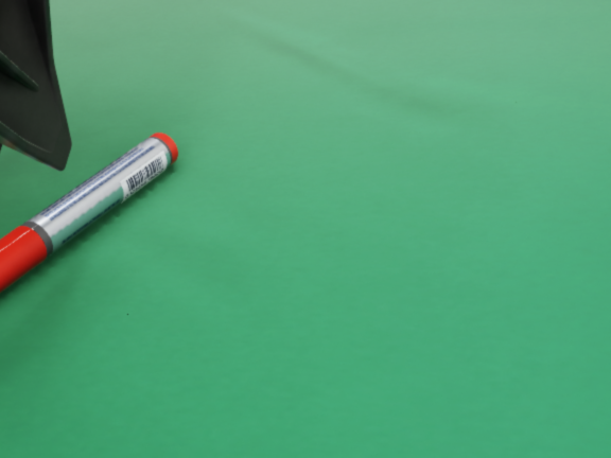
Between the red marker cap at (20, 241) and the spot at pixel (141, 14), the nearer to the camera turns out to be the red marker cap at (20, 241).
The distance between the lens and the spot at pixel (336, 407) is 299 millimetres.
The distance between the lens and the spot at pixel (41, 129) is 365 millimetres.
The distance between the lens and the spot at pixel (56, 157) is 375 millimetres.
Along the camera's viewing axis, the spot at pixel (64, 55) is 637 millimetres out.
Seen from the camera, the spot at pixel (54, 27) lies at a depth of 694 millimetres.
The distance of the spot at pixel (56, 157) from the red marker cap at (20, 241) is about 39 millimetres.
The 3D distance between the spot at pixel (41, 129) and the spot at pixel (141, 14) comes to 347 millimetres.
